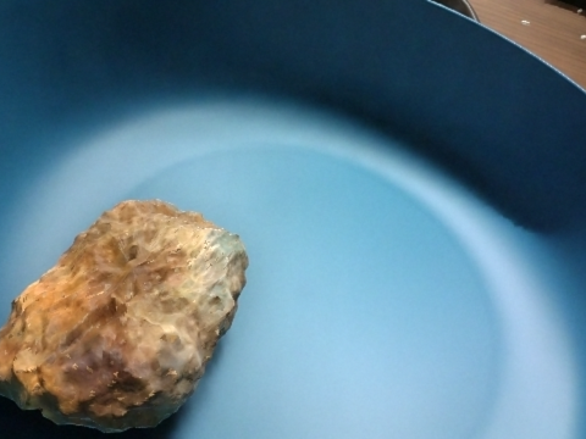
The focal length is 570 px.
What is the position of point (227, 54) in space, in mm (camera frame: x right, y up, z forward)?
(-23, 57, 200)

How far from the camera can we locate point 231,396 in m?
0.138

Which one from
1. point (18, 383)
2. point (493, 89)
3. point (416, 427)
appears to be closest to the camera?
point (18, 383)

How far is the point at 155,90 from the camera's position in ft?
0.628

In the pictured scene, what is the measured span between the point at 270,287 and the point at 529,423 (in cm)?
7.9

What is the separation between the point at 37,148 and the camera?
0.163 m

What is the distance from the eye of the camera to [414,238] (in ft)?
0.614

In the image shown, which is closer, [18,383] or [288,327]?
[18,383]

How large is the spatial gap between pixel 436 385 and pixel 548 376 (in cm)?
3.5

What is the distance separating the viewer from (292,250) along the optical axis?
0.565ft

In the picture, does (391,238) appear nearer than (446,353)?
No

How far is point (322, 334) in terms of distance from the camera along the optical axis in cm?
15.5

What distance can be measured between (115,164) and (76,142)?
0.013 metres

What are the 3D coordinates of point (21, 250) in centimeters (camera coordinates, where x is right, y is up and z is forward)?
(-6.9, -0.8, 14.8)

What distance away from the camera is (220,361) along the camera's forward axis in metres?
0.144

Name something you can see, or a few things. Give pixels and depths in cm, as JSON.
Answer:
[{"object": "brown food scrap", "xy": [141, 265], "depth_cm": 13.0}]

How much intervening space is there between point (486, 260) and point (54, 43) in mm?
147

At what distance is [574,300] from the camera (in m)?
0.173
